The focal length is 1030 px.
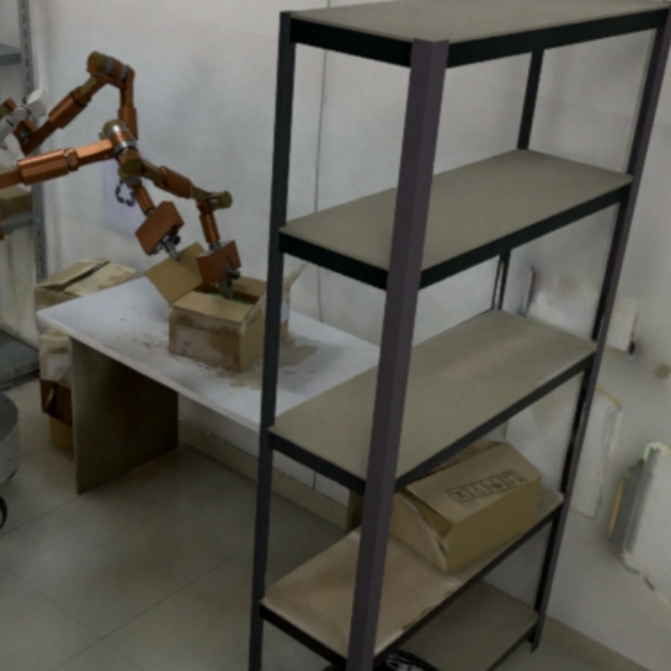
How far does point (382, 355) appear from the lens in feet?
5.975

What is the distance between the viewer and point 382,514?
6.406ft

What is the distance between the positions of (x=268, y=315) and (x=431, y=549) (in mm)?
791

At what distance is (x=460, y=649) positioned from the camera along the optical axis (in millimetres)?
2781

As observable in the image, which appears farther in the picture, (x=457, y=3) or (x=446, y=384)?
(x=446, y=384)

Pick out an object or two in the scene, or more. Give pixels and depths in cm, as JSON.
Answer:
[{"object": "black rack", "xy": [499, 370], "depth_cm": 240.2}]

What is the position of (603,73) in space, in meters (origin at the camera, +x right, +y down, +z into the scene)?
(0.619, -0.605, 2.417)

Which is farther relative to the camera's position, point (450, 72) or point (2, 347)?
point (2, 347)

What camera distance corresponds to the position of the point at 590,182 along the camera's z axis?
231.8 centimetres

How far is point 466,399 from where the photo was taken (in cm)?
226.0

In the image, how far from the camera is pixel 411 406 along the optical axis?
2.211 metres

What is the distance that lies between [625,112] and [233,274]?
1138 mm

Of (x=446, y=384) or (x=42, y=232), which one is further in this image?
(x=42, y=232)

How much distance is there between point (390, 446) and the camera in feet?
6.198

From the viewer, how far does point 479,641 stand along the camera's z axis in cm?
281.8

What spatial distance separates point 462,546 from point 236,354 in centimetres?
84.9

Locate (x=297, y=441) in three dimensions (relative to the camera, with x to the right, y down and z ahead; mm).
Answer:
(-76, 213, 2046)

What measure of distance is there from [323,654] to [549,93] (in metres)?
1.418
